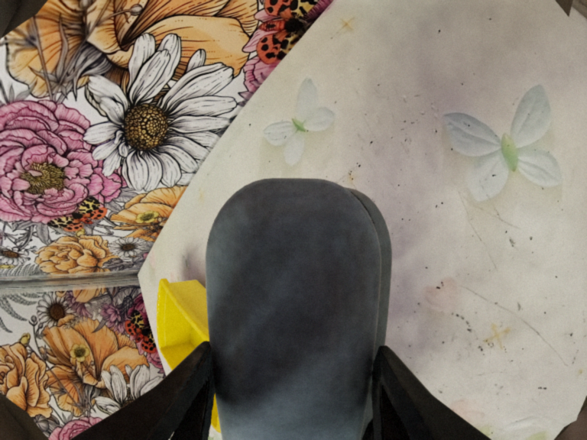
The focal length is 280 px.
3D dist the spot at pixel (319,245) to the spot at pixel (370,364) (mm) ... 48
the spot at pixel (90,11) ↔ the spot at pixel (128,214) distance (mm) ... 469
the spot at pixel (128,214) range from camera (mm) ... 572
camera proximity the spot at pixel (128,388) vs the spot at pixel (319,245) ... spot at pixel (319,245)
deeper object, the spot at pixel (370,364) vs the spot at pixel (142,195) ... spot at pixel (142,195)
